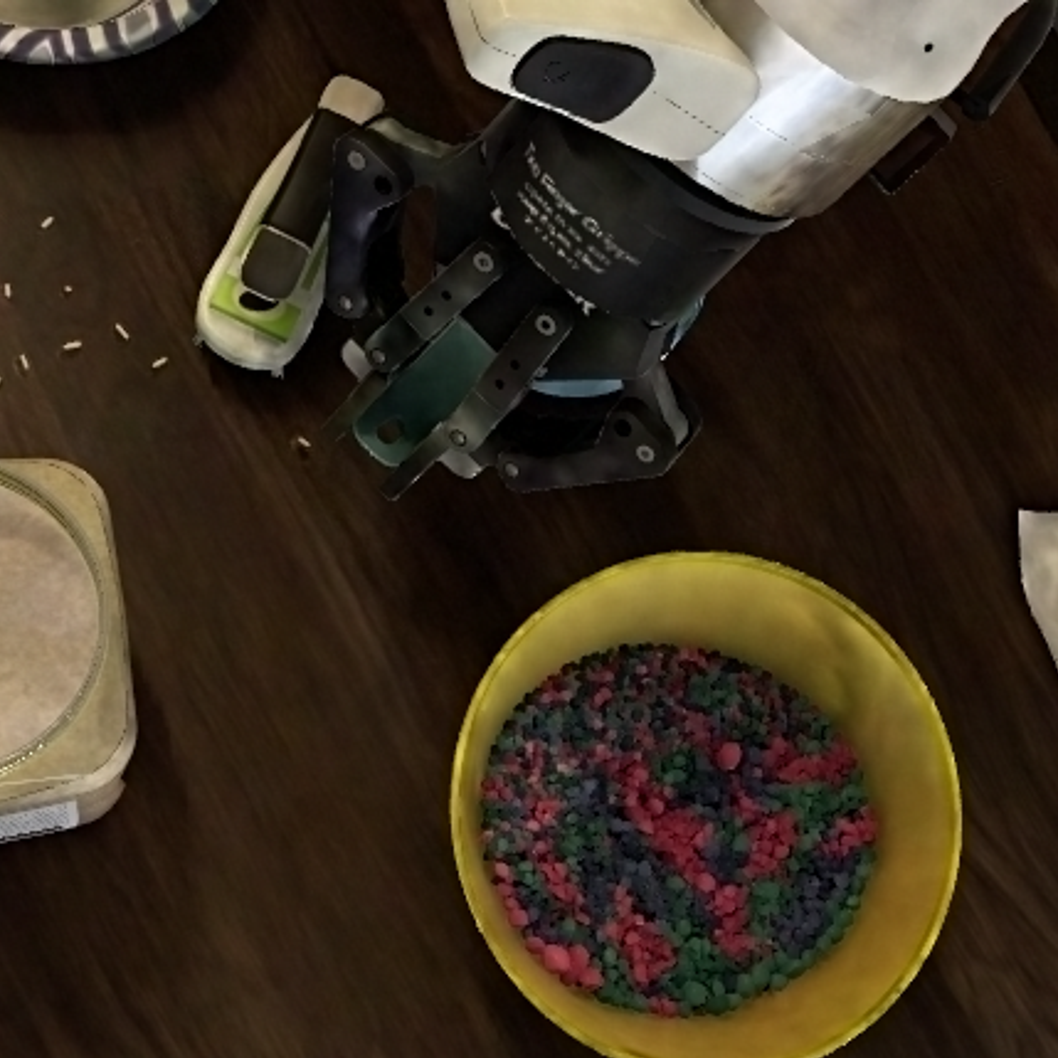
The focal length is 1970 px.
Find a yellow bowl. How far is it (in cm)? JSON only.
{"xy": [738, 588], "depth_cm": 67.7}
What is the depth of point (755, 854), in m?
0.683
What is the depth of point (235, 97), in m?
0.725
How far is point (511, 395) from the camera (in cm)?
57.7
